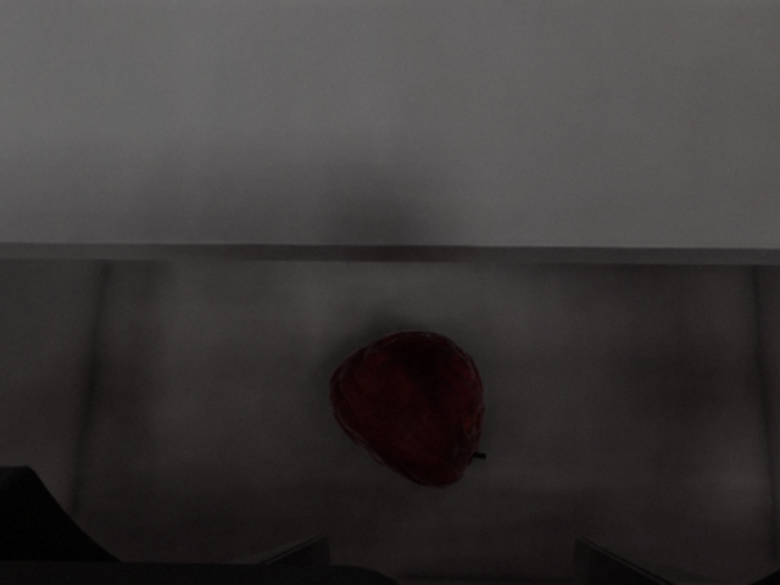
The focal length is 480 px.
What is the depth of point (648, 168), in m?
0.101
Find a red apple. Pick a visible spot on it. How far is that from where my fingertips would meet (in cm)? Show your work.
Where the fingertips would meet: at (450, 547), depth ~ 14.6 cm
Red apple: at (412, 380), depth ~ 19.8 cm
Ahead = object depth - fingertip depth = 19.8 - 14.6 = 5.2 cm
Right of the fingertips ~ -1.4 cm
Down from the fingertips ~ -4.1 cm
Distance = sqrt(ahead**2 + right**2 + down**2) = sqrt(5.2**2 + (-1.4)**2 + (-4.1)**2) = 6.8 cm
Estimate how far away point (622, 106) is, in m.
0.104
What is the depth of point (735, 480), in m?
0.252
